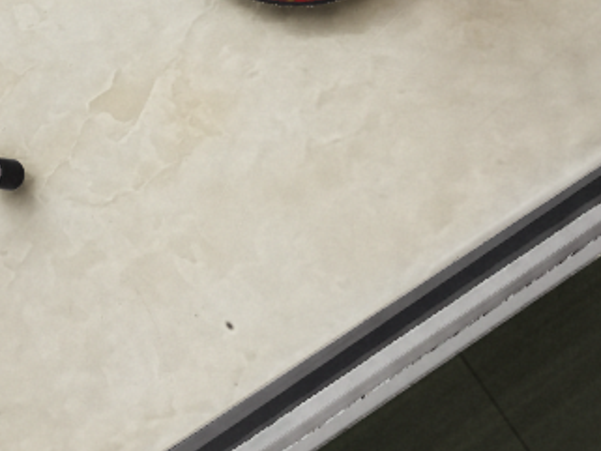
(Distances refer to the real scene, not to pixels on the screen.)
The Euclidean distance from pixel column 244, row 341 to pixel column 248, row 36 measures 19 cm.
distance from pixel column 497, row 10 to pixel column 165, row 105 is roughly 22 cm
Along the camera's viewing axis, pixel column 244, row 341 is 67 cm out.
